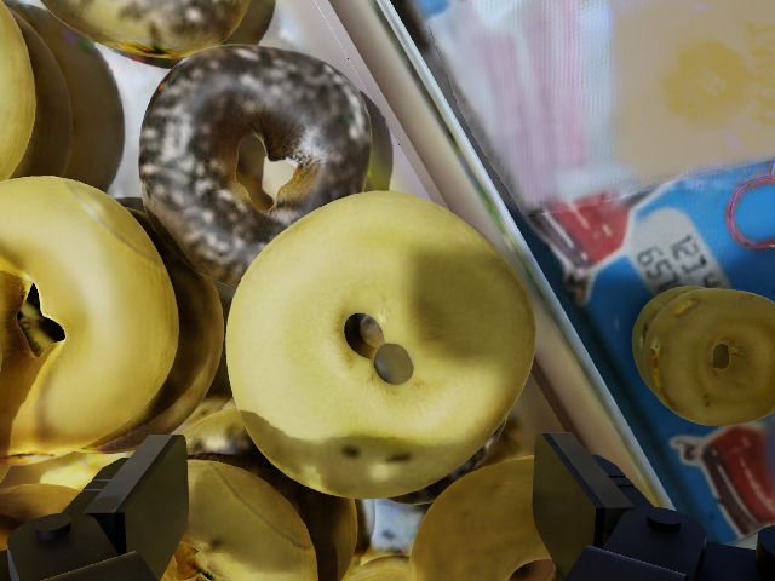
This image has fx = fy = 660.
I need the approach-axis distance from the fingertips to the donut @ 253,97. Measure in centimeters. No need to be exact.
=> I'd say 5 centimeters.
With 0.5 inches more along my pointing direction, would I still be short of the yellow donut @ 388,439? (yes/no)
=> Yes.
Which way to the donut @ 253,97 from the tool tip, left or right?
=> Left, as far as I can tell.
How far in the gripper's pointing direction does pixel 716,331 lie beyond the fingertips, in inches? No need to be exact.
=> I'd say 8 inches.
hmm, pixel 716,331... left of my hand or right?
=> I'm going with right.
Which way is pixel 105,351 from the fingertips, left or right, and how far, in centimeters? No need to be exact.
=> 6 centimeters left to line up with pixel 105,351.
